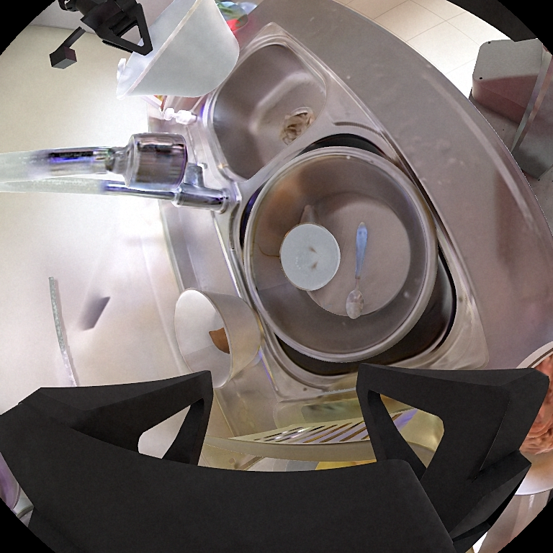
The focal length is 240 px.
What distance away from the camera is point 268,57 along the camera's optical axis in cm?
40.8

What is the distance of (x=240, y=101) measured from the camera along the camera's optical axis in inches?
20.36

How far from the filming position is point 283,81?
484 millimetres

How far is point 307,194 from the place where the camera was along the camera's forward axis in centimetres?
41.2

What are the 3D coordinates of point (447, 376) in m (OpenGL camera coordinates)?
(0.042, -0.025, -0.046)

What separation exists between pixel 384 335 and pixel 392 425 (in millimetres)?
251

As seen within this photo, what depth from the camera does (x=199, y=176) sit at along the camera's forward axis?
39.6 cm

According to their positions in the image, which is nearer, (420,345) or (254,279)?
(420,345)

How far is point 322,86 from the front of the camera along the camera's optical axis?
43.8cm

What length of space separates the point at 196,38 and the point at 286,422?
0.515 meters

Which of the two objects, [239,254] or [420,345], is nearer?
[420,345]

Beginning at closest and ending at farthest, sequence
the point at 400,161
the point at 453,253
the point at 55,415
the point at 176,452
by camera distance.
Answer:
the point at 55,415 → the point at 176,452 → the point at 453,253 → the point at 400,161

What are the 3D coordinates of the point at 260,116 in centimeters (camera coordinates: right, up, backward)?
(-4.5, 44.4, -57.5)

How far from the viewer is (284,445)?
14.6 cm

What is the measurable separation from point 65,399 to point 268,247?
42.7 centimetres

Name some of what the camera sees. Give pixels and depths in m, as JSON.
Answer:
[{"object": "tap", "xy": [157, 156], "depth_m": 0.162}, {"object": "white knobbed fixture", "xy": [189, 117], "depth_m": 0.473}, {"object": "white plastic container", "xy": [181, 68], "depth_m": 0.160}, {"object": "blue handled spoon", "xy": [353, 312], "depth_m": 0.393}, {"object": "white plastic tub", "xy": [232, 310], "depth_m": 0.370}]

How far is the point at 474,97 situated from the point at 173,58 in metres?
0.868

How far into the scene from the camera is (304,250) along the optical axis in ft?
1.449
